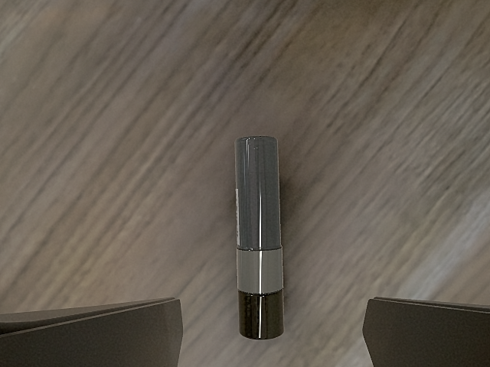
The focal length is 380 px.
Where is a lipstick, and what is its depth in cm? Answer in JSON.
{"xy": [268, 320], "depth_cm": 13.9}
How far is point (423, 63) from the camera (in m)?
0.16
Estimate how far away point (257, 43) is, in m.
0.16
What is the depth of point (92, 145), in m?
0.16
